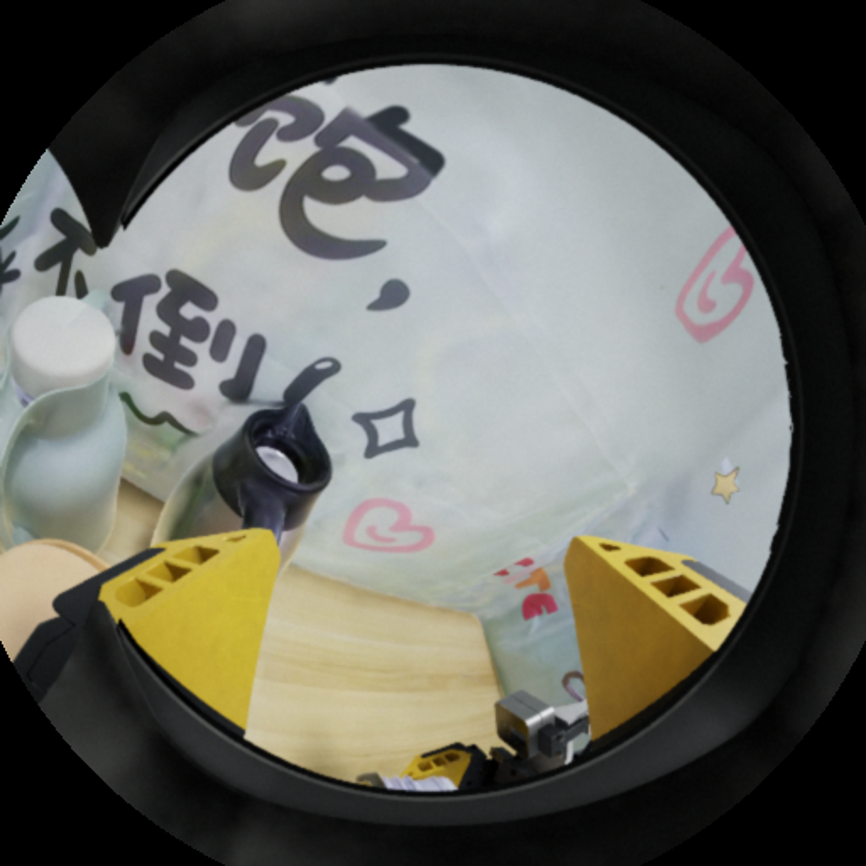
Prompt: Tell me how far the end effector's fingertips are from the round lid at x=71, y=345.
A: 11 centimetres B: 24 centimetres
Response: B

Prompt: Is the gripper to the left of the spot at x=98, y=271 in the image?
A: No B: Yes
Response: A

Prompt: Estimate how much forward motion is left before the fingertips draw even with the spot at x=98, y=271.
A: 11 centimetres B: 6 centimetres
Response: A

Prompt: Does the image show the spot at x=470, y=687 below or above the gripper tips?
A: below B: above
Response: A

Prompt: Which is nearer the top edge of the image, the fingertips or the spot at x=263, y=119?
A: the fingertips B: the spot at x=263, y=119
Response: B

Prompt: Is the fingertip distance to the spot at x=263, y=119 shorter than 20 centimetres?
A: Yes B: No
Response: B

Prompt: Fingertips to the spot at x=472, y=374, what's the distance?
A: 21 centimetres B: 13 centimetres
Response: A

